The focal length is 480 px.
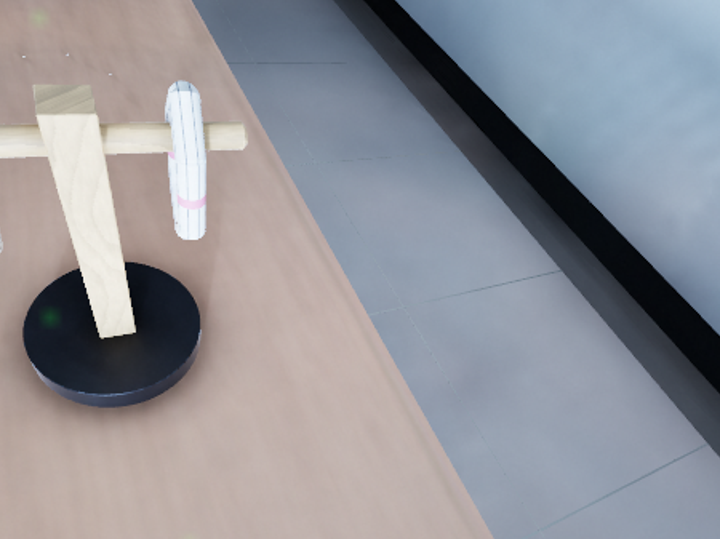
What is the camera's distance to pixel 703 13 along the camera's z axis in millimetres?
1364

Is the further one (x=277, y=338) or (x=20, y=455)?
(x=277, y=338)

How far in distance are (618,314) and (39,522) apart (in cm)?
161.4

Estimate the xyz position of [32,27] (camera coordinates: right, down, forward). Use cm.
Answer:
(-20.0, -14.4, 29.9)

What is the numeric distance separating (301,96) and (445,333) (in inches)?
42.48

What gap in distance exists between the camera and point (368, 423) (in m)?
0.180

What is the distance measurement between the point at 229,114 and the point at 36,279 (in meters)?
0.155

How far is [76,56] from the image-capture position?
29.1 centimetres

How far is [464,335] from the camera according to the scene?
126.1 centimetres

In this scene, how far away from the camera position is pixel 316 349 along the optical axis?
0.196 meters

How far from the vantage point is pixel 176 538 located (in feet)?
0.436

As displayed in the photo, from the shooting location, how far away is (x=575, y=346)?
134.6 cm

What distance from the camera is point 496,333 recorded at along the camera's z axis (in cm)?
129.7

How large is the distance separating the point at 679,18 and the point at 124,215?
1.618m

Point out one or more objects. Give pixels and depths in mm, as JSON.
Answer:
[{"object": "post", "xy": [146, 333], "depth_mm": 166}]

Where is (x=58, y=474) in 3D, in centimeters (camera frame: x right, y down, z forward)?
(-9.6, 6.5, 13.6)

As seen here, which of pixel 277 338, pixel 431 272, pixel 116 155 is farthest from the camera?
pixel 431 272

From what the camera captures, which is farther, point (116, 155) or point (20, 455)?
point (116, 155)
